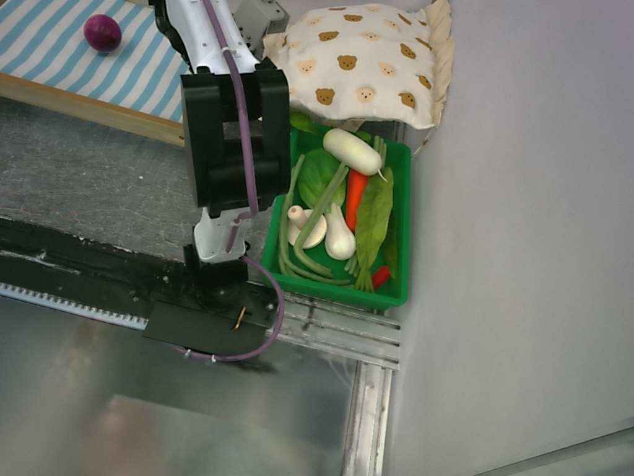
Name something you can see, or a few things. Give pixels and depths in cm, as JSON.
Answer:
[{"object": "purple onion", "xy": [104, 41], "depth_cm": 89.7}, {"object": "green beans", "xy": [300, 238], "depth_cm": 81.7}, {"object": "white radish", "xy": [340, 139], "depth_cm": 92.7}, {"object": "white bear print pillow", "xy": [361, 74], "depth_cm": 92.7}, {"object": "long green leafy vegetable", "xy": [369, 212], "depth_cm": 88.8}]

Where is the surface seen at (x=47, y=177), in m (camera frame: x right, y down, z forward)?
(-0.482, -0.108, 0.863)

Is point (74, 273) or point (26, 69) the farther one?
point (26, 69)

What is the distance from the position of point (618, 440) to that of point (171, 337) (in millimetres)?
594

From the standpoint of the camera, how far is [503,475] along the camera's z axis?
0.46 m

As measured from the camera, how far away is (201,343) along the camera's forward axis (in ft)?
2.44

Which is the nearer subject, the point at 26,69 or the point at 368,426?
the point at 368,426

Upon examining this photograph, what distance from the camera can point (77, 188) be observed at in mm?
862

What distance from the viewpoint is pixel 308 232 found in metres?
0.83

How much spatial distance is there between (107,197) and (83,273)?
0.514 ft

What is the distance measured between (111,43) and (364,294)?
26.04 inches

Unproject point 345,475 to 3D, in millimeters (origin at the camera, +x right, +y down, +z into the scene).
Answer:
(41, 337, 686)

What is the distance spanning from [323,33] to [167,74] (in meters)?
0.32

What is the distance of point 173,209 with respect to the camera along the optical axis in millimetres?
876

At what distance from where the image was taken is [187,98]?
39.6cm

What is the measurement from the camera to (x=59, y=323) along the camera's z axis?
72.3 cm

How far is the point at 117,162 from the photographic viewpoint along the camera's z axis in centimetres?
91.0

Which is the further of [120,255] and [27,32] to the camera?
[27,32]
